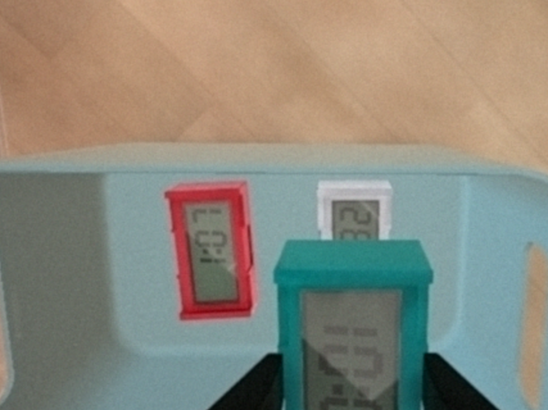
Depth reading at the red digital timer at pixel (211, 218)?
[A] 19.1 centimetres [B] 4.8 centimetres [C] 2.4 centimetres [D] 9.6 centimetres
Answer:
A
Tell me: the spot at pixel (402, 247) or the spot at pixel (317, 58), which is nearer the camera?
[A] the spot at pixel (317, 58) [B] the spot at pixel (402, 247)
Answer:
B
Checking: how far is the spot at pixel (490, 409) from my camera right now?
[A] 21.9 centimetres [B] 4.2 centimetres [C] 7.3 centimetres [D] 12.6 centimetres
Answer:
C
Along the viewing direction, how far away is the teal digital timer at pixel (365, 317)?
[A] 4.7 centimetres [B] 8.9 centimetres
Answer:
B
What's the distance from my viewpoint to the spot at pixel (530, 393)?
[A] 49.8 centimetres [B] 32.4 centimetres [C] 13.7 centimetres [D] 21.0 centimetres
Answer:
D
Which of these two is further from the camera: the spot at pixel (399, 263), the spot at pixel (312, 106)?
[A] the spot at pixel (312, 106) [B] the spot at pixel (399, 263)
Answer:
A
